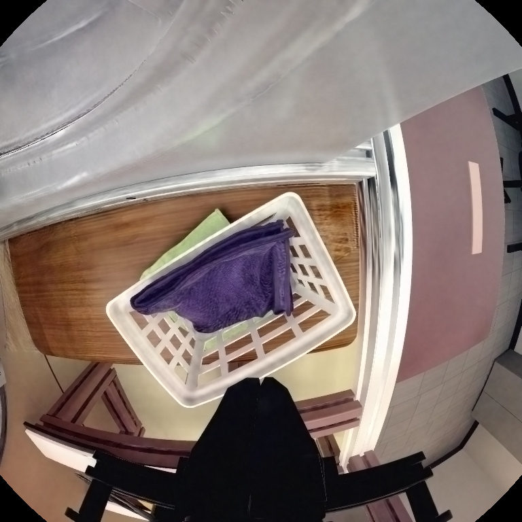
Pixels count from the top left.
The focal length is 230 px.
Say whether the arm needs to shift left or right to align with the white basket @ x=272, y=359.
right
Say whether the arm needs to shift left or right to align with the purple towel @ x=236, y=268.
left
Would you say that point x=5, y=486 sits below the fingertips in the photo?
Yep
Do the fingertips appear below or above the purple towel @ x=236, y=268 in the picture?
Below
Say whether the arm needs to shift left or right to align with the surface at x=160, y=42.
left
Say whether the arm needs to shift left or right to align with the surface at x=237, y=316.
left
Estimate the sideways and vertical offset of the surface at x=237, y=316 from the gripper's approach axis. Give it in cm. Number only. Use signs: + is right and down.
[-1.8, 3.3]
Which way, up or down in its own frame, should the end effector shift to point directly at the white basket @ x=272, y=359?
down
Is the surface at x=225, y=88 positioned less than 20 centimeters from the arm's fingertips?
Yep
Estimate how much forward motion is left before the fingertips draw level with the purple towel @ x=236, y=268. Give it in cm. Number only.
10.2
